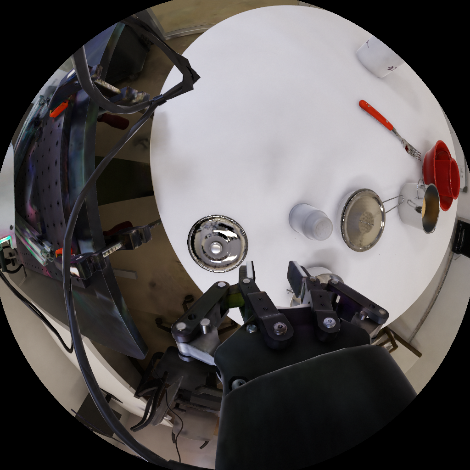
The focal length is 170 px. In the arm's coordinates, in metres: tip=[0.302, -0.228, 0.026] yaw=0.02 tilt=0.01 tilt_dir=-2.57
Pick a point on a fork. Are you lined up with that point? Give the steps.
Fork: pixel (382, 120)
Going straight down, the gripper lands at: (261, 242)
Error right in the image ≈ 0.225 m
Error up in the image ≈ 0.235 m
Image right, in the arm's axes = (cos(yaw), sin(yaw)) = (cos(0.02), sin(0.02)) = (1.000, 0.020)
Image up, in the arm's axes = (-sin(yaw), cos(yaw)) = (-0.020, 1.000)
Move = error right · image right + error up · image up = 0.225 · (1.000, 0.020) + 0.235 · (-0.020, 1.000) = (0.220, 0.239) m
Target = tip + move = (0.302, -0.228) + (0.220, 0.239) = (0.522, 0.011) m
Distance to move = √(0.220² + 0.239²) = 0.325 m
Lined up (within 0.02 m)? 0.325 ≥ 0.02, so no
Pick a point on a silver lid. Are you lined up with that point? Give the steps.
Silver lid: pixel (210, 234)
Going straight down, the gripper lands at: (261, 242)
Error right in the image ≈ -0.075 m
Error up in the image ≈ 0.012 m
Image right, in the arm's axes = (cos(yaw), sin(yaw)) = (cos(0.02), sin(0.02)) = (1.000, 0.020)
Image up, in the arm's axes = (-sin(yaw), cos(yaw)) = (-0.020, 1.000)
Move = error right · image right + error up · image up = -0.075 · (1.000, 0.020) + 0.012 · (-0.020, 1.000) = (-0.075, 0.011) m
Target = tip + move = (0.302, -0.228) + (-0.075, 0.011) = (0.227, -0.217) m
Distance to move = √((-0.075)² + 0.011²) = 0.076 m
Lined up (within 0.02 m)? 0.076 ≥ 0.02, so no
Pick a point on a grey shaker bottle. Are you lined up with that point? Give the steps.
Grey shaker bottle: pixel (309, 224)
Going straight down, the gripper lands at: (261, 242)
Error right in the image ≈ 0.047 m
Error up in the image ≈ 0.042 m
Image right, in the arm's axes = (cos(yaw), sin(yaw)) = (cos(0.02), sin(0.02)) = (1.000, 0.020)
Image up, in the arm's axes = (-sin(yaw), cos(yaw)) = (-0.020, 1.000)
Move = error right · image right + error up · image up = 0.047 · (1.000, 0.020) + 0.042 · (-0.020, 1.000) = (0.046, 0.043) m
Target = tip + move = (0.302, -0.228) + (0.046, 0.043) = (0.348, -0.185) m
Distance to move = √(0.046² + 0.043²) = 0.063 m
Lined up (within 0.02 m)? 0.063 ≥ 0.02, so no
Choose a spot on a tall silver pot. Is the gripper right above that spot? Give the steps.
Tall silver pot: pixel (411, 190)
Going straight down, the gripper lands at: (261, 242)
Error right in the image ≈ 0.286 m
Error up in the image ≈ 0.112 m
Image right, in the arm's axes = (cos(yaw), sin(yaw)) = (cos(0.02), sin(0.02)) = (1.000, 0.020)
Image up, in the arm's axes = (-sin(yaw), cos(yaw)) = (-0.020, 1.000)
Move = error right · image right + error up · image up = 0.286 · (1.000, 0.020) + 0.112 · (-0.020, 1.000) = (0.284, 0.118) m
Target = tip + move = (0.302, -0.228) + (0.284, 0.118) = (0.586, -0.110) m
Distance to move = √(0.284² + 0.118²) = 0.308 m
Lined up (within 0.02 m)? 0.308 ≥ 0.02, so no
